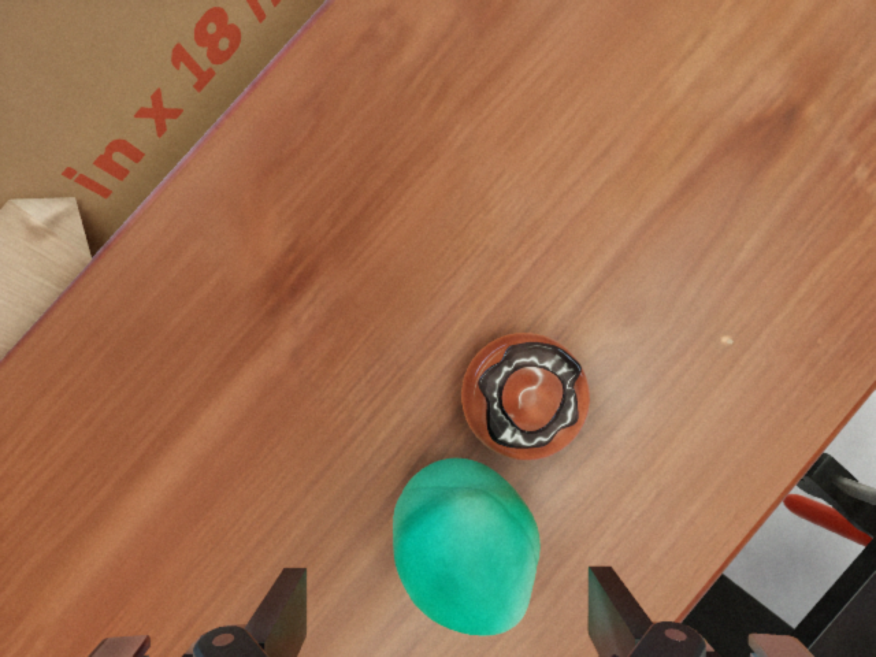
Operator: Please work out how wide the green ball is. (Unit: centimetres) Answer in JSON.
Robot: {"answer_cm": 6.3}
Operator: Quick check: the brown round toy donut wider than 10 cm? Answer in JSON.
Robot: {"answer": false}
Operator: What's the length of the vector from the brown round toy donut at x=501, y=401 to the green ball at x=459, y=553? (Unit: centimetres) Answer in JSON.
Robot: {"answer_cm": 6.8}
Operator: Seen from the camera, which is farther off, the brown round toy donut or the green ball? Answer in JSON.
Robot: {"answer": "brown round toy donut"}
